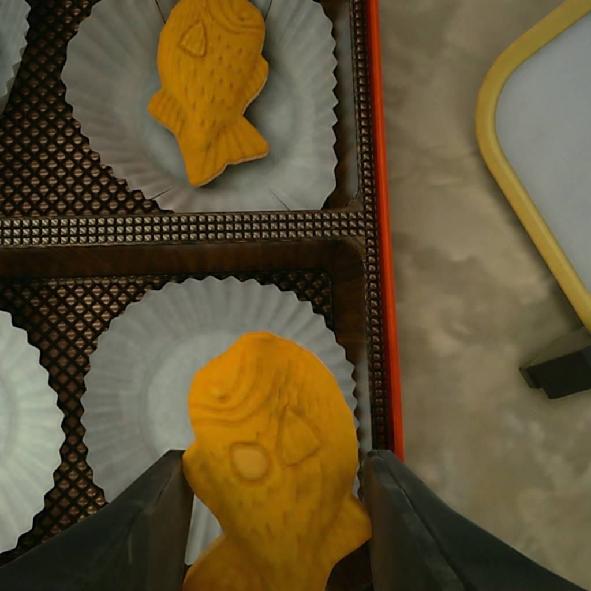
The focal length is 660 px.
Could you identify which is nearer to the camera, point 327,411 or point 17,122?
point 327,411

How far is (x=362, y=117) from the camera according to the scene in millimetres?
190

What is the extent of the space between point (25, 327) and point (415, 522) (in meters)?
0.163

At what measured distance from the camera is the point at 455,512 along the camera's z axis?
0.339 ft

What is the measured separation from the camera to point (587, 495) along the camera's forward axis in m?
0.236

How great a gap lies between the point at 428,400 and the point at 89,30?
166mm

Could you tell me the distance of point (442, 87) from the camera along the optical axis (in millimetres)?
245

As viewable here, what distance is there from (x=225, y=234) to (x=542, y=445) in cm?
13.8

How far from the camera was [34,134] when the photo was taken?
0.227 m

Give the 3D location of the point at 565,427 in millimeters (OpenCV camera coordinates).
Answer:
(97, 47, 237)

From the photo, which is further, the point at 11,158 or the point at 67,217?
the point at 11,158

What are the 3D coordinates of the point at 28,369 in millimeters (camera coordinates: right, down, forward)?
(-81, 22, 203)

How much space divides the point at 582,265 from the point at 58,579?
184 millimetres

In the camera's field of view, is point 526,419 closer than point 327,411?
No

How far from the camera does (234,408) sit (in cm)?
13.0

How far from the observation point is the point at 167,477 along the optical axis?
0.123 m

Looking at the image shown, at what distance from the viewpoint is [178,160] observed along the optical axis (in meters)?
0.228
